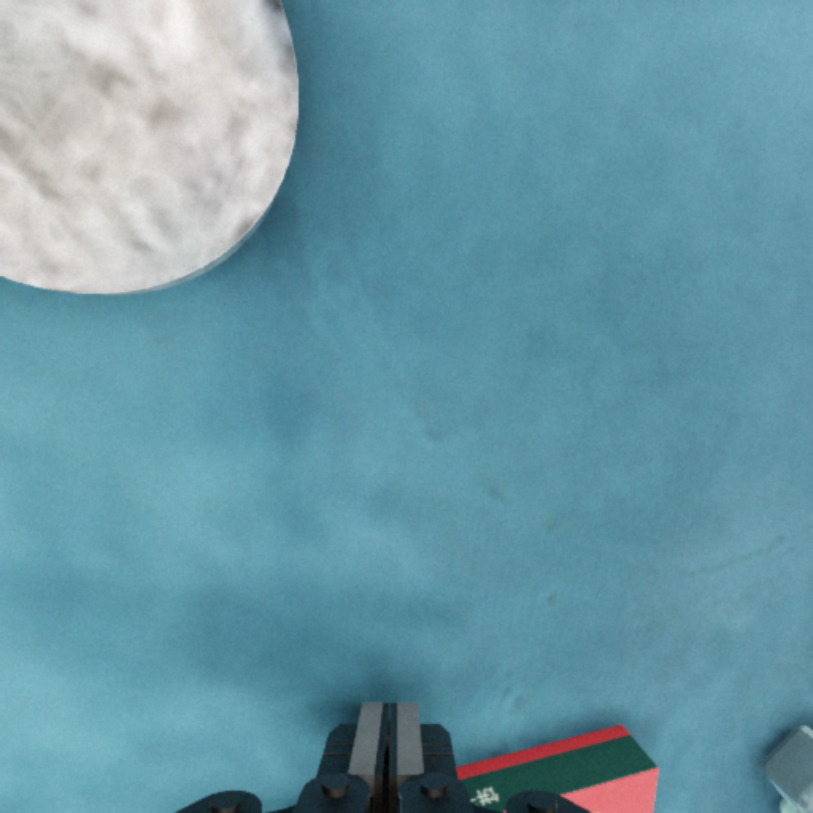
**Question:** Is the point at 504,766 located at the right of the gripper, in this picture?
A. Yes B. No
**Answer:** A

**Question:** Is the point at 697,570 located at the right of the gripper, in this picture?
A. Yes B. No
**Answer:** A

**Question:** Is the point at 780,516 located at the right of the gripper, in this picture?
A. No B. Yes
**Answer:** B

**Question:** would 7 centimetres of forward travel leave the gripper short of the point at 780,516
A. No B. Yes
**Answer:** A

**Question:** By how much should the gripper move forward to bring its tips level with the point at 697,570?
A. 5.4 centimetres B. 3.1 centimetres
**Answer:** B

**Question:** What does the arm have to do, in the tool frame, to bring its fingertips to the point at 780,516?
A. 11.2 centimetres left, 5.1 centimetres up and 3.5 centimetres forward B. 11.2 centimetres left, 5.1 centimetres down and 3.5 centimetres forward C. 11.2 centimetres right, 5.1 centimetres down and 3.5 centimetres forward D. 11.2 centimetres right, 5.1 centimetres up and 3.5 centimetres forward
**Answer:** D

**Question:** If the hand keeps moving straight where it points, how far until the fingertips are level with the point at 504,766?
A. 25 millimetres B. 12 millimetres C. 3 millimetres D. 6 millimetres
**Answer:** A

